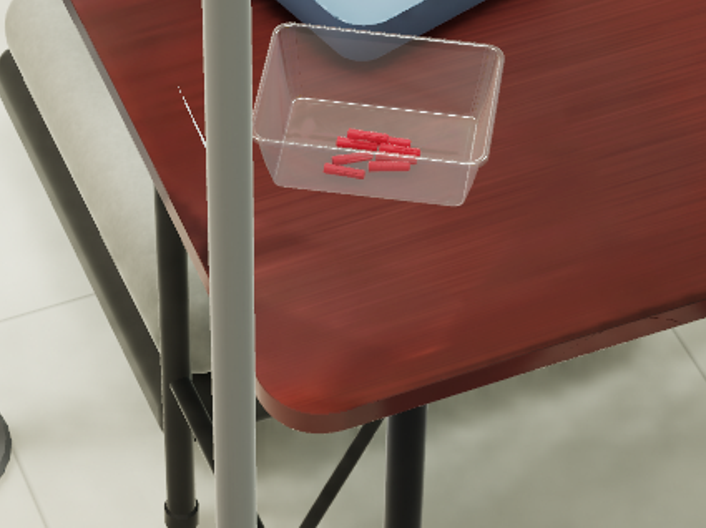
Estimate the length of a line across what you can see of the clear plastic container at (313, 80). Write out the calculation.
True span ~ 14.4 cm
Opposite edges: (256, 100), (493, 128)
Span in pixels = sqrt((493 - 256)**2 + (128 - 100)**2) = 239 px
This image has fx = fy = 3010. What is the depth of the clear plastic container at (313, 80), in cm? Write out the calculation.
Distance from the camera = focal length * true span / span in pixels = 3010 * 14.4 / 239 = 181.4 cm
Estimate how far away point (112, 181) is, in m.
2.59
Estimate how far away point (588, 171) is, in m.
1.84
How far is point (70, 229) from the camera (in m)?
2.69
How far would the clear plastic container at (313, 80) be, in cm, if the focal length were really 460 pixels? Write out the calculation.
Distance from the camera = focal length * true span / span in pixels = 460 * 14.4 / 239 = 27.7 cm
